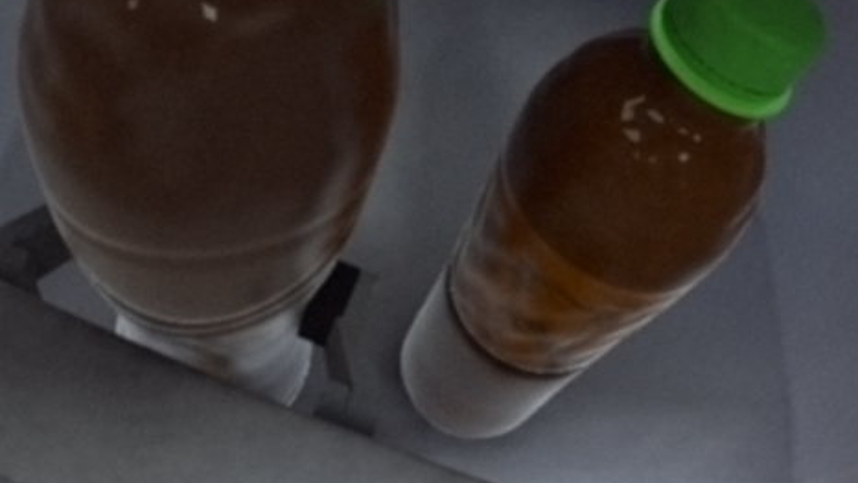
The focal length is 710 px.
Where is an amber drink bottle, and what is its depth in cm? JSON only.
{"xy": [604, 209], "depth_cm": 14.2}
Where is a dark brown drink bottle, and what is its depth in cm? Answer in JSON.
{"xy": [271, 63], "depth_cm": 7.9}
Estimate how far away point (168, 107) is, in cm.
7.9
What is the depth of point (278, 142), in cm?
8.8
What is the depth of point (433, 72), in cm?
37.3
